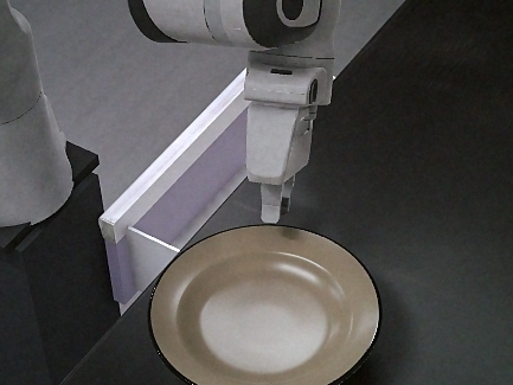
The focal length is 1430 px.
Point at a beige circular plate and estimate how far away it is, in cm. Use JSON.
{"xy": [226, 297], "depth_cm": 144.4}
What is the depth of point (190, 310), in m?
1.426
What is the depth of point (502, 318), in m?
1.444
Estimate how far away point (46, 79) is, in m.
2.915
